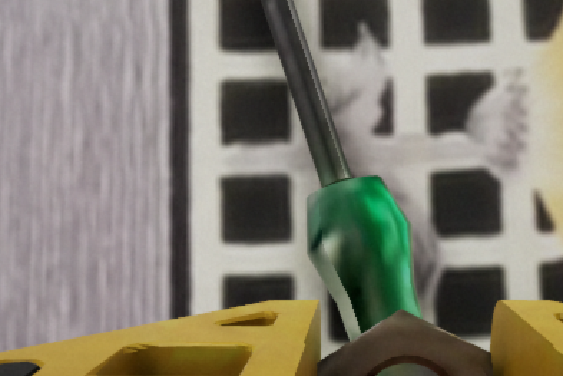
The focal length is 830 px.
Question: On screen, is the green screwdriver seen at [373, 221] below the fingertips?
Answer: No.

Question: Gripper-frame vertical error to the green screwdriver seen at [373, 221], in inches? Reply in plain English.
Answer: The up/down move of the end effector in its own frame that lines it up with the green screwdriver seen at [373, 221] is 0.5 in down.

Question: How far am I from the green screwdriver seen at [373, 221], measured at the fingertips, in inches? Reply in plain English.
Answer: From the fingertips, the distance to the green screwdriver seen at [373, 221] comes to 2.1 in.

